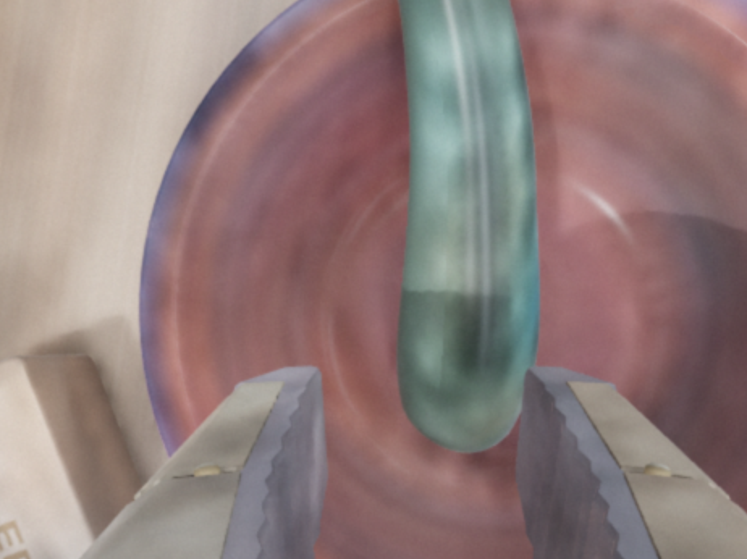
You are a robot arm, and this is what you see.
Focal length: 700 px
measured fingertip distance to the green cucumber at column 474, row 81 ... 7 cm
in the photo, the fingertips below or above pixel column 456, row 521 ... Above
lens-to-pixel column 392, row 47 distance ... 16 cm
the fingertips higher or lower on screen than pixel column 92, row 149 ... Lower
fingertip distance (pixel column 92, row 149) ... 15 cm
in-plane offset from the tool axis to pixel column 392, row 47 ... Left: 1 cm, up: 6 cm
